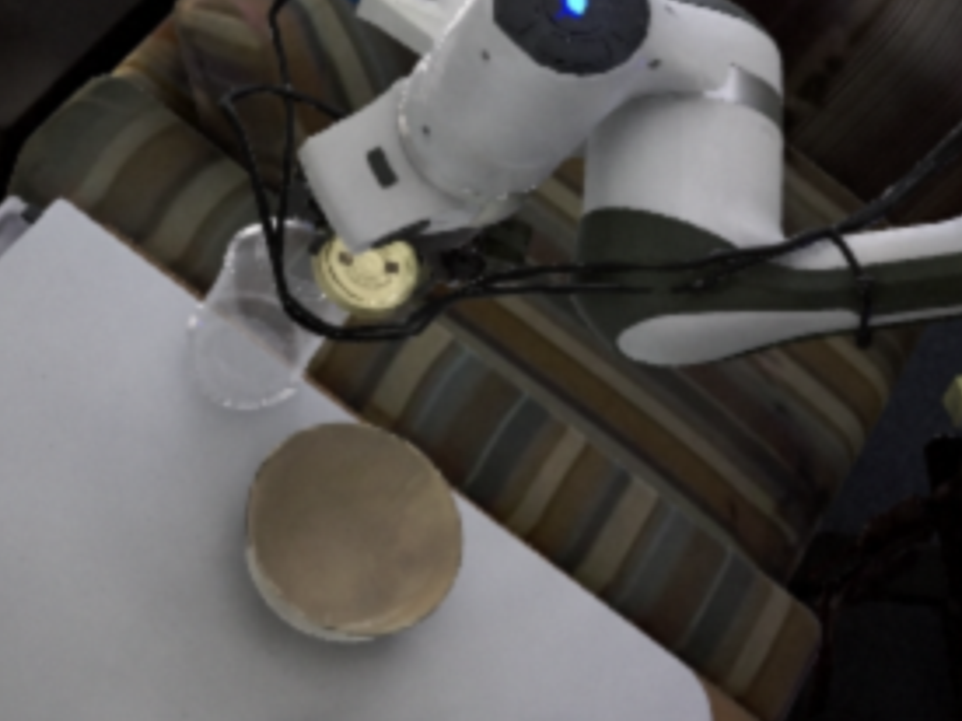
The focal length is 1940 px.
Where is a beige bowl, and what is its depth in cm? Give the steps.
Location: (320, 512)
Edges: (244, 532), (460, 532)
Size in pixels = 460 - 244 = 216 px
Physical size ≈ 14.4 cm
Distance from the camera = focal length * physical size / size in pixels = 1940 * 14.4 / 216 = 129.3 cm
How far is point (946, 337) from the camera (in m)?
2.569
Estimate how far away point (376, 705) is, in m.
1.296
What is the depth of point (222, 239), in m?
1.474
